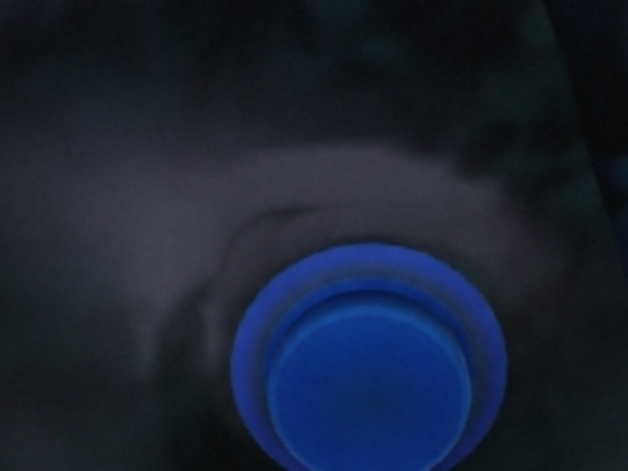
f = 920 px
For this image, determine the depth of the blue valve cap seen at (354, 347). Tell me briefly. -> Close to 6 in.
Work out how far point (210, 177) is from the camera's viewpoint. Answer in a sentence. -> That's 6 in.
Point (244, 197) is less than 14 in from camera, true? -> yes
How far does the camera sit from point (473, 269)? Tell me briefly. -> About 7 in.
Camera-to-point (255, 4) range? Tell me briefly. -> Approximately 6 in.
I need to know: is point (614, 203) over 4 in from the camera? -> yes
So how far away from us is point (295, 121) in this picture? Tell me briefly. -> Around 6 in.
